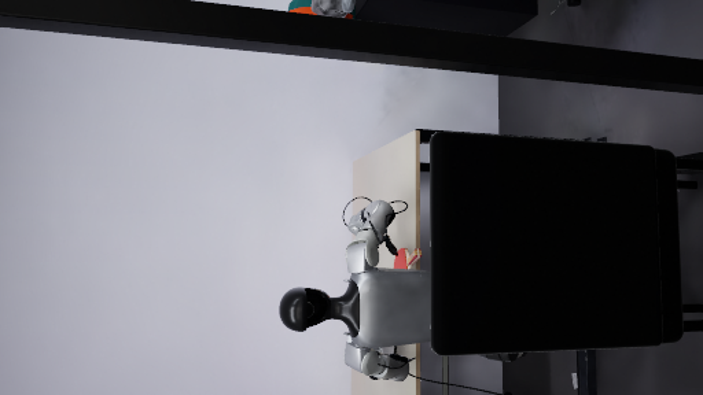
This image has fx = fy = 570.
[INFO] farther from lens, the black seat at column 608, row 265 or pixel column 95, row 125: pixel column 95, row 125
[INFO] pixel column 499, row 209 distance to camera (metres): 1.14
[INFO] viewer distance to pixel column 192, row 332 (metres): 2.44
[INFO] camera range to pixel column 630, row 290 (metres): 1.20
